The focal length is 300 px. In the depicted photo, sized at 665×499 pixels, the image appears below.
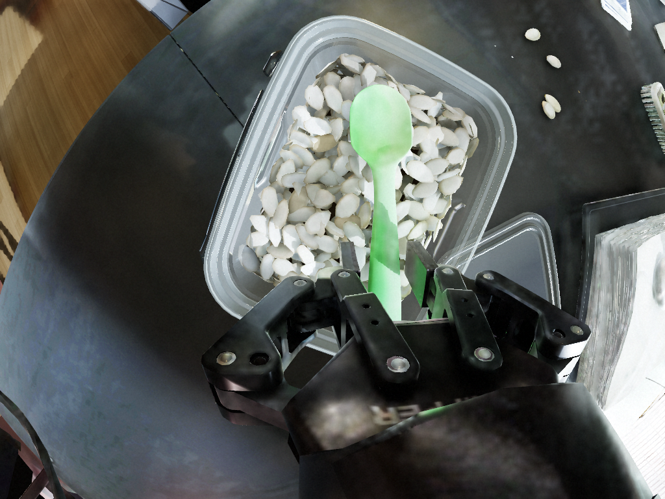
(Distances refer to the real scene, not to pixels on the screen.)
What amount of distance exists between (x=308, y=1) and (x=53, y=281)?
37.6 cm

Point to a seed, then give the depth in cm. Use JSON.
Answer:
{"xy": [292, 204], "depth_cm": 17.3}

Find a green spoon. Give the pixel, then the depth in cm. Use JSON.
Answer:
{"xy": [390, 127], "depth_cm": 15.8}

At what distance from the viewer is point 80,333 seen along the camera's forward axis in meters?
0.242

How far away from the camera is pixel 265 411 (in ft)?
0.240

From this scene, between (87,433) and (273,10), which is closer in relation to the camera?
(273,10)

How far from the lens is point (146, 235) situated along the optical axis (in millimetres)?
220

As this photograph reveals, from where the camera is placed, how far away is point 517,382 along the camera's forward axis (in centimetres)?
6.7

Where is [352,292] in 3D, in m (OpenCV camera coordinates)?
(0.007, 0.016, 0.110)

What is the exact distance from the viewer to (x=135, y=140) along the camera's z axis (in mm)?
201

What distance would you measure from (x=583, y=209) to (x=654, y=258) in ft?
0.304

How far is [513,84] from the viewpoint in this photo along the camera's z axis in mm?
196

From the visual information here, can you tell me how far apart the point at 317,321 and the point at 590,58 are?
1.215 feet

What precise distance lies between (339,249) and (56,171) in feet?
0.962

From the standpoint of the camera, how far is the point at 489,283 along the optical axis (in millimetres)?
114

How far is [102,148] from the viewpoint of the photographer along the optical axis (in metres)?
0.200

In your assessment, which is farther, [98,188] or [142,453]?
[142,453]

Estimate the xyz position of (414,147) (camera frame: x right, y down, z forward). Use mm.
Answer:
(51, -63, 173)

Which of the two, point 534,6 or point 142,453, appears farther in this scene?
point 142,453
